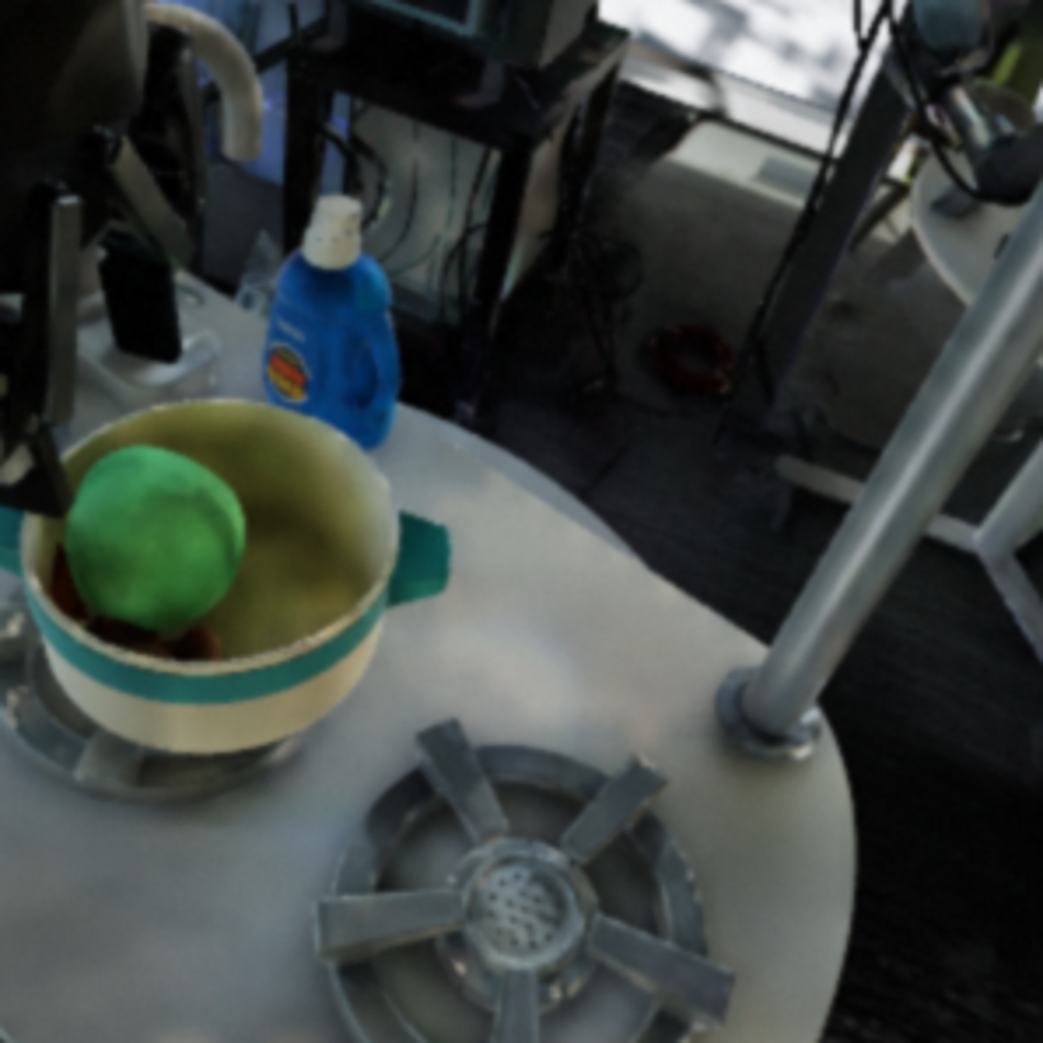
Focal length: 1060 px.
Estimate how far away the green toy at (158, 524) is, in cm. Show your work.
True span ≈ 6.0 cm
Edge pixels: (125, 619), (184, 455)
Span in pixels = √((184 − 125)² + (619 − 455)²) = 174 px
Distance = focal length × true span / span in pixels = 1060 × 6.0 / 174 = 36.6 cm
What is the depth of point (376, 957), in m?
0.353
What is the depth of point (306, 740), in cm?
40.5
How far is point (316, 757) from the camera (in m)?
0.401
